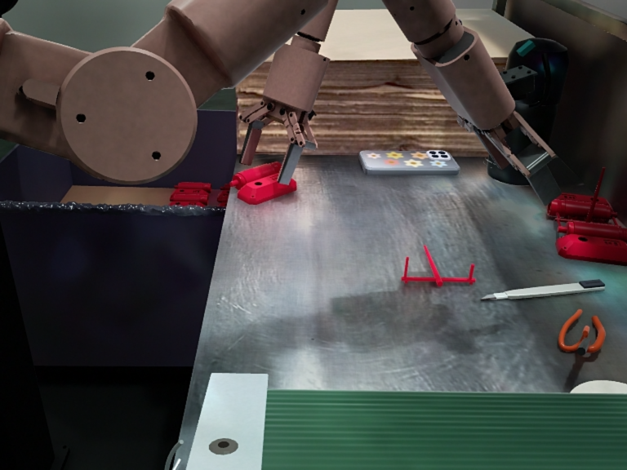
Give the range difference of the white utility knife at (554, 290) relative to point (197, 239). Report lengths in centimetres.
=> -36.5
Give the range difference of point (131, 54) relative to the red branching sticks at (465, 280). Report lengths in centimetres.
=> -44.1
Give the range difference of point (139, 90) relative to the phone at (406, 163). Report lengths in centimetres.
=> -72.7
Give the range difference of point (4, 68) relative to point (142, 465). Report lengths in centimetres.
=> -75.6
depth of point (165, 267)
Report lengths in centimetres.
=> 111.9
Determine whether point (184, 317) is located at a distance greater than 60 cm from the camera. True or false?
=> true
